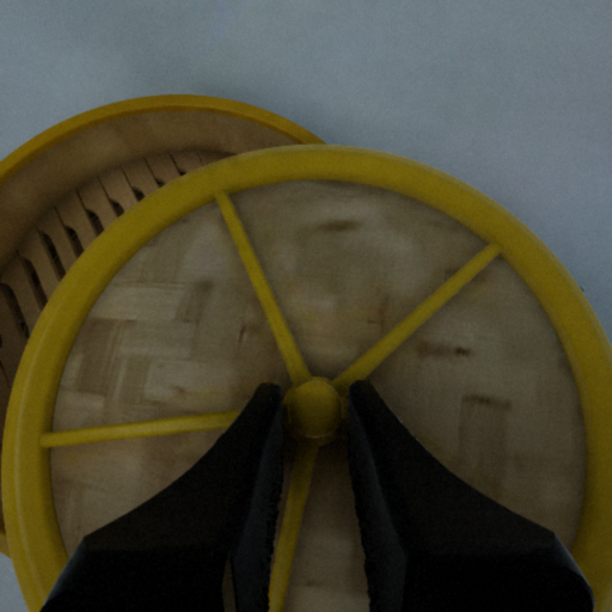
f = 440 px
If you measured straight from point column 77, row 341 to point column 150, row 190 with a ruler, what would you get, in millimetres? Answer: 113
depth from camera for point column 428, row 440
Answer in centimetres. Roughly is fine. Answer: 13
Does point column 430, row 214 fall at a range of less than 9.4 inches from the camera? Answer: yes
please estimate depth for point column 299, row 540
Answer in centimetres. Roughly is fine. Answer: 12
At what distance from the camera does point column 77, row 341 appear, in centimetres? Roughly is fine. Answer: 15
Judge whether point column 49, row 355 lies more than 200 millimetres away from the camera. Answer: no
